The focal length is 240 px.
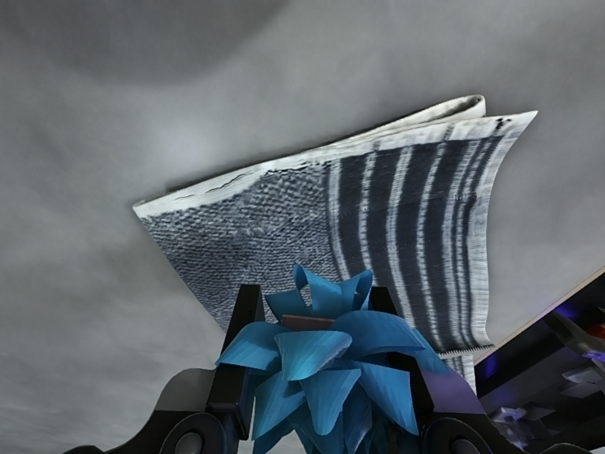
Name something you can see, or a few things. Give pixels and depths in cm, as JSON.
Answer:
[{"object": "blue gift bow", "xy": [345, 384], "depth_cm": 5.5}]

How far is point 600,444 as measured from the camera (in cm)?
28.0

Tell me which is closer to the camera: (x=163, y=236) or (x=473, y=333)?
(x=163, y=236)

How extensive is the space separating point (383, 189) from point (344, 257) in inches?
2.33

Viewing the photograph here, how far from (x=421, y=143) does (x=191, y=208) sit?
13.1cm

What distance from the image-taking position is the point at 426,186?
0.474 ft

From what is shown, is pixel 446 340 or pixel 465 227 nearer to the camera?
pixel 465 227

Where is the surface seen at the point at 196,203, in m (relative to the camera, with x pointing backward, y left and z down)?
(-0.141, 0.061, -0.013)

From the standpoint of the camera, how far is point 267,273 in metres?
0.17

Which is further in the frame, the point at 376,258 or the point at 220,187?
the point at 376,258

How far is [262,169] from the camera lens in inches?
5.30

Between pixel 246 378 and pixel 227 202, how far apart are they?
0.334 feet

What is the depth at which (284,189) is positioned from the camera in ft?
0.46

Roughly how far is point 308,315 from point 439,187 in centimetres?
12.0

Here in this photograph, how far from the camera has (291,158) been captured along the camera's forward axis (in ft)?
0.43

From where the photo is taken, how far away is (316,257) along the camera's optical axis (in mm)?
173

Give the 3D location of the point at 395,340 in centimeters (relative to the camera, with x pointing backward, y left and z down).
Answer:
(-5.0, -1.9, 2.3)

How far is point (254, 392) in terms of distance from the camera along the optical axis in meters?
0.07
